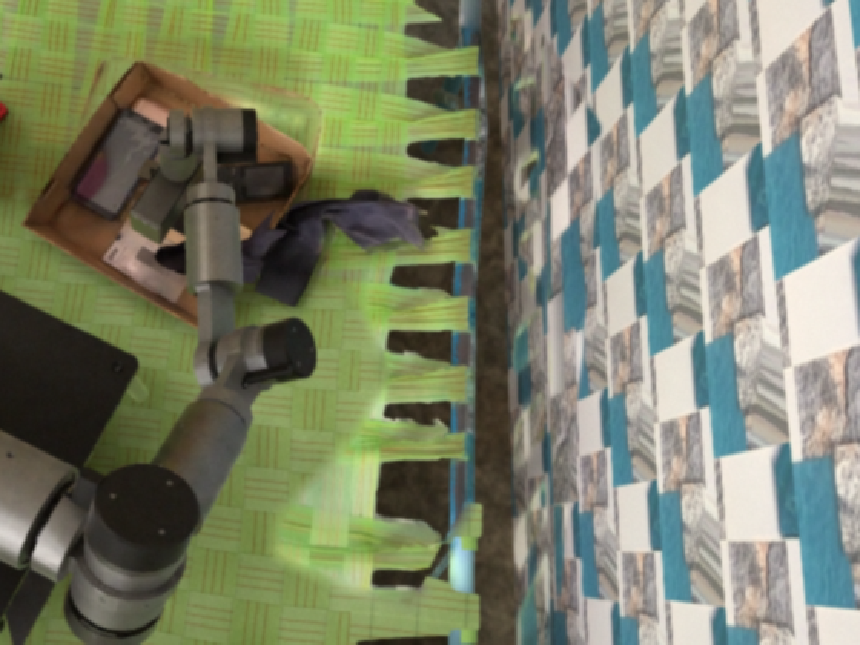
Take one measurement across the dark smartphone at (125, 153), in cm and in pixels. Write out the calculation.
Real span ≈ 15.8 cm
Edge pixels: (90, 209), (148, 118)
Apparent span = √((148 − 90)² + (209 − 118)²) = 108 px
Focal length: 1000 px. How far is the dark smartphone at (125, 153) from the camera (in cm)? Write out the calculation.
Distance = focal length × real span ÷ apparent span = 1000 × 15.8 ÷ 108 = 146.3 cm
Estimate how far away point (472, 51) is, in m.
1.507
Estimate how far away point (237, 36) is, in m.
1.534
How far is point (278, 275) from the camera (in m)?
1.408
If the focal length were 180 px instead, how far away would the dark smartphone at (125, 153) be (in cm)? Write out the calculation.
Distance = focal length × real span ÷ apparent span = 180 × 15.8 ÷ 108 = 26.3 cm
